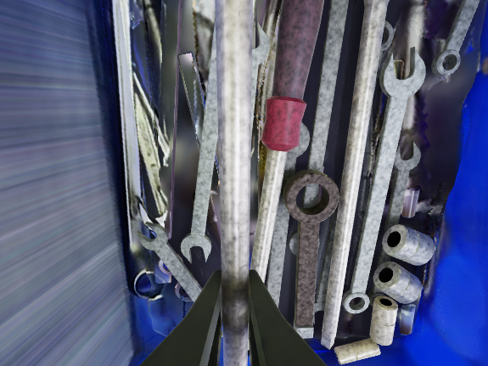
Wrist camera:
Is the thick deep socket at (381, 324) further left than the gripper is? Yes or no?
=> No.
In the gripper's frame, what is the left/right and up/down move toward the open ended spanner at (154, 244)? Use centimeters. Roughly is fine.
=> left: 6 / down: 4
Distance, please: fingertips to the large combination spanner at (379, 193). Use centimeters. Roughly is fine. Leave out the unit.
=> 14
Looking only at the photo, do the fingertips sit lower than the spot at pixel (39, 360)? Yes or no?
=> No.
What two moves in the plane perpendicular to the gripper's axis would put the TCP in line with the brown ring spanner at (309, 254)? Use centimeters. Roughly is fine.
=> right: 6 / down: 5
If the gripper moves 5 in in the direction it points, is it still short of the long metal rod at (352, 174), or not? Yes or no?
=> No.
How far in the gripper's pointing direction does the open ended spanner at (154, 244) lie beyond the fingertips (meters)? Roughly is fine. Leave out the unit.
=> 0.08
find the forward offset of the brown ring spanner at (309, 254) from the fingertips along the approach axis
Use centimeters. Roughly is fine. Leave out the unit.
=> 7
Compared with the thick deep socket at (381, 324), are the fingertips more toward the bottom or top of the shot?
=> Top.
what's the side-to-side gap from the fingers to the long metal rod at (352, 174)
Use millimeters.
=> right: 80
